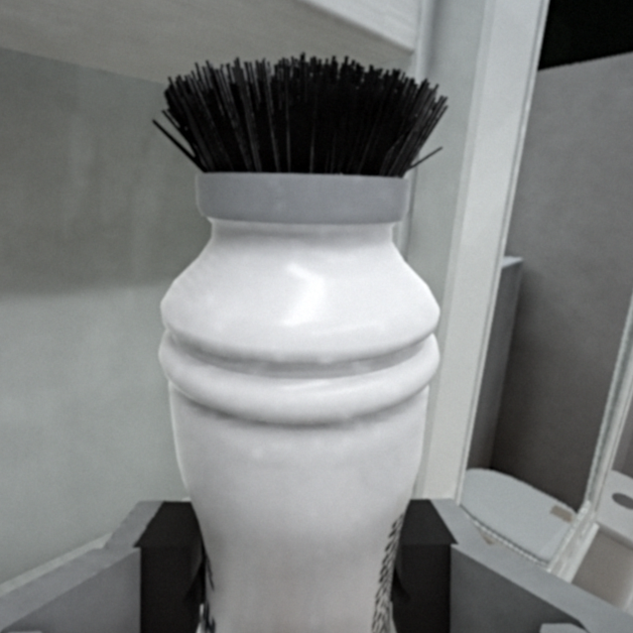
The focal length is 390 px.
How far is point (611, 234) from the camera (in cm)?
26.5
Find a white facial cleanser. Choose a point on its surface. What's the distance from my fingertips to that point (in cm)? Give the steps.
Where the fingertips would meet: pixel (297, 529), depth ≈ 8.3 cm
White facial cleanser: pixel (257, 354), depth ≈ 3.9 cm
Forward = object depth − fingertip depth = 3.9 − 8.3 = -4.4 cm
Right of the fingertips ≈ -0.3 cm
Down from the fingertips ≈ -4.4 cm
Total distance = √(forward² + right² + down²) = √((-4.4)² + (-0.3)² + (-4.4)²) = 6.2 cm
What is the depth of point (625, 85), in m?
0.214
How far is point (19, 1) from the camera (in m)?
0.089
